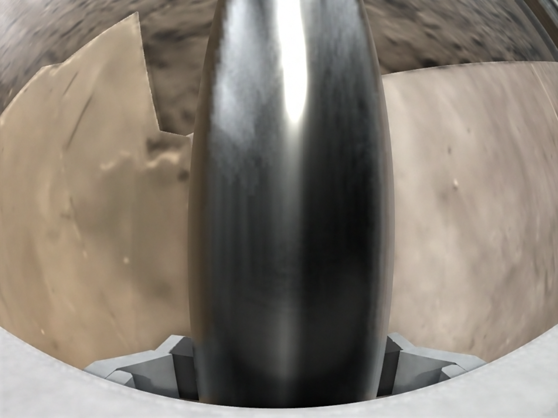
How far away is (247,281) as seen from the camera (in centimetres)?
4.0

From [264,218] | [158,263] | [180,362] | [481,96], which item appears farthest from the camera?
[481,96]

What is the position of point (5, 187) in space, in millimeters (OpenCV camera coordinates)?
(-183, -15, 93)

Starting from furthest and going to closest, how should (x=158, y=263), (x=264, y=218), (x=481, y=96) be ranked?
(x=481, y=96) → (x=158, y=263) → (x=264, y=218)

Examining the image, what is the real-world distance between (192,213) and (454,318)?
13.6cm

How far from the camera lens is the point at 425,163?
106mm

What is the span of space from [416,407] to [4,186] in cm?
22.3

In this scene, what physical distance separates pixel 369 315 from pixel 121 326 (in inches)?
4.15

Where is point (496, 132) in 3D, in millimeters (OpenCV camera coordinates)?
(138, -48, 109)

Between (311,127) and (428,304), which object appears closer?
(311,127)

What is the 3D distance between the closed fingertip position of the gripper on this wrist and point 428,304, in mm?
75

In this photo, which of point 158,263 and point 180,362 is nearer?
point 180,362

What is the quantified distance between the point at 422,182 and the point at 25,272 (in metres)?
0.228

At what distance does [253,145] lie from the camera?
0.134 ft

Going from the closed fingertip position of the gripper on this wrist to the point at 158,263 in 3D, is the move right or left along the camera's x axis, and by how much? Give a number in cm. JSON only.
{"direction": "left", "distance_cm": 5.1}

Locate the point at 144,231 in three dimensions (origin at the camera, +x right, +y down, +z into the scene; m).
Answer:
(-0.055, 0.009, 0.091)

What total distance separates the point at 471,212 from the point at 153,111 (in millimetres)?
165

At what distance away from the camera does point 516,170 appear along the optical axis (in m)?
0.108

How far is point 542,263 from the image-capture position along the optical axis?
4.09 inches

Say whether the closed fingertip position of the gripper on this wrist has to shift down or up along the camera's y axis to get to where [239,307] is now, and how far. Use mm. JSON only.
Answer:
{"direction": "up", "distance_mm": 38}

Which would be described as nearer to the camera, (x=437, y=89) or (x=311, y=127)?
(x=311, y=127)

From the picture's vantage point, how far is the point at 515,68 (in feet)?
0.379

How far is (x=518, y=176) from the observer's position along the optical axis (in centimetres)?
10.8

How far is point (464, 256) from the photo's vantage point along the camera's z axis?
0.339ft

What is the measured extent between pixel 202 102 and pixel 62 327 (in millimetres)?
139

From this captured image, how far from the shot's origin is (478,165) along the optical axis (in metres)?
0.107

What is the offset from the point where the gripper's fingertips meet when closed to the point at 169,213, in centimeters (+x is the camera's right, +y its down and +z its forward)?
(-4.6, -5.3, 1.2)
